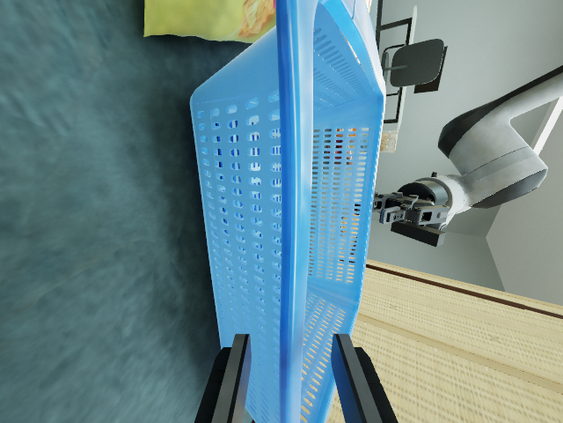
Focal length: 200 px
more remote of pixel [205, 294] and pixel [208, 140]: Pixel [205, 294].
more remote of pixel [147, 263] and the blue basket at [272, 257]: Pixel [147, 263].
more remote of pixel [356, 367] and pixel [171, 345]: Pixel [171, 345].
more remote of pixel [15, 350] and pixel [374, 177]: Pixel [374, 177].
